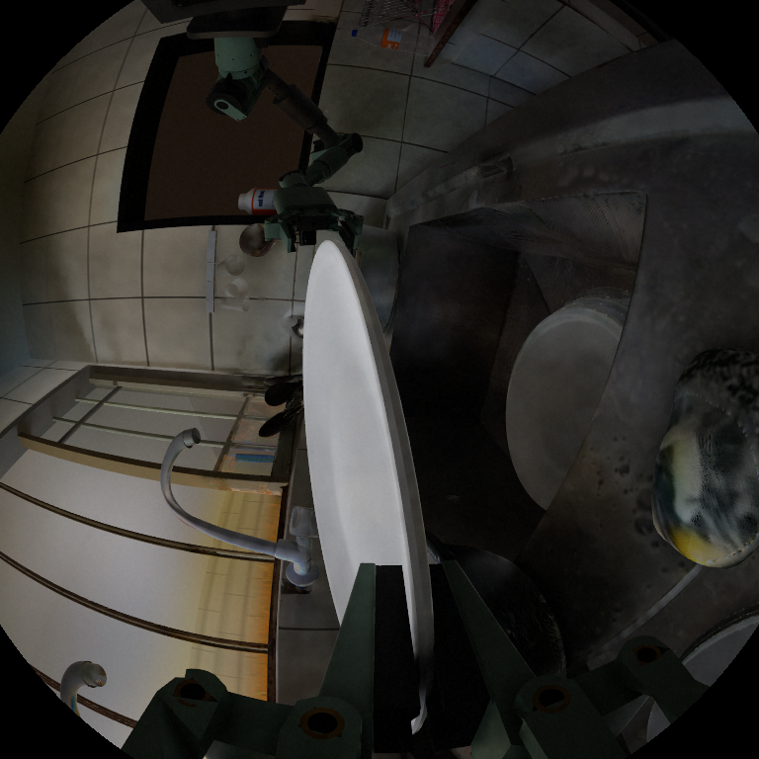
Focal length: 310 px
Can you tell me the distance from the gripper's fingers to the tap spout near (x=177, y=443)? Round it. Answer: 37 centimetres
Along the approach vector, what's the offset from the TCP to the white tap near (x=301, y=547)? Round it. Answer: 30 centimetres
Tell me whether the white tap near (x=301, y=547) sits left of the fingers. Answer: yes
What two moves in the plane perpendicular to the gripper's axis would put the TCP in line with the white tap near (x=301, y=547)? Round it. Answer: left by 11 centimetres, down by 15 centimetres
